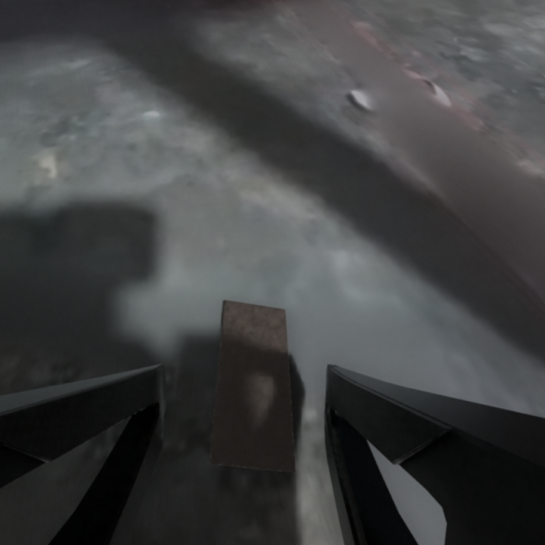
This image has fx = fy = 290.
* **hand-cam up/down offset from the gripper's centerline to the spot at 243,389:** 0.010 metres down
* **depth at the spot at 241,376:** 0.108 metres
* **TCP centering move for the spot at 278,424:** 0.011 metres right / 0.019 metres down
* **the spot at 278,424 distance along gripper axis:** 0.007 metres
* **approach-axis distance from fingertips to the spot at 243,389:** 0.014 metres
